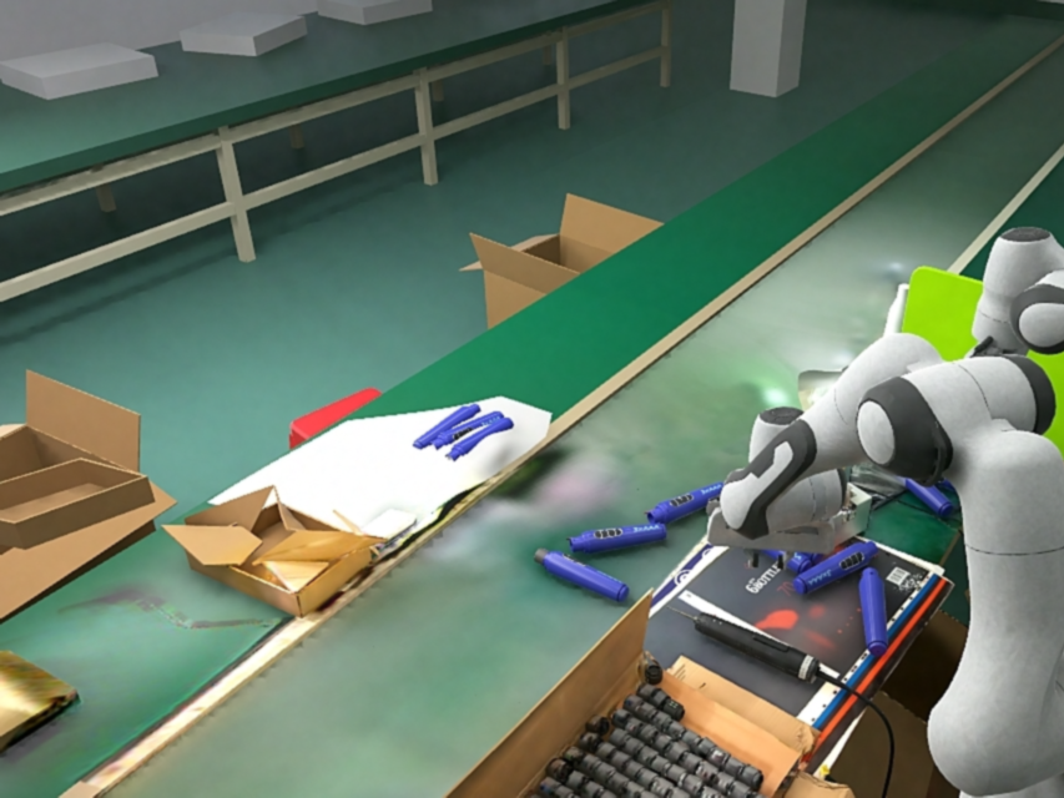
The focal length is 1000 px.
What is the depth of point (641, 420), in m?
2.138
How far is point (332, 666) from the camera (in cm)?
154.4
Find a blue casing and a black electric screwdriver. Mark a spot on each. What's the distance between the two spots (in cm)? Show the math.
Blue casing: at (823, 572), depth ~ 167.3 cm
Black electric screwdriver: at (754, 646), depth ~ 153.1 cm
Offset across the image ~ 16.0 cm
Depth offset = 167.3 - 153.1 = 14.2 cm
Distance = sqrt(offset across the image**2 + depth offset**2) = sqrt(16.0**2 + 14.2**2) = 21.4 cm
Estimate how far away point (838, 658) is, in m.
1.556
